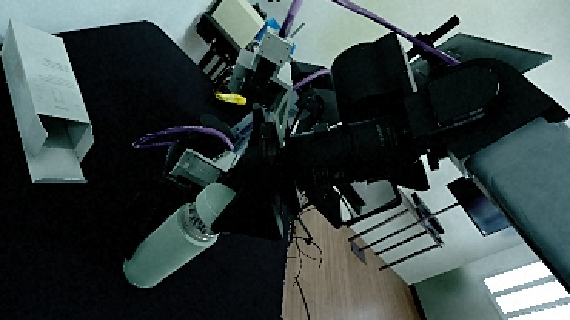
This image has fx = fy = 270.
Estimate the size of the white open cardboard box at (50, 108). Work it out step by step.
True size ≈ 24.7 cm
Edges: (30, 26), (68, 183)
Size in the image = √((68 - 30)² + (183 - 26)²) = 162 px
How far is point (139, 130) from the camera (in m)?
0.56
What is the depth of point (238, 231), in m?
0.29
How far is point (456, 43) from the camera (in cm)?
107.7
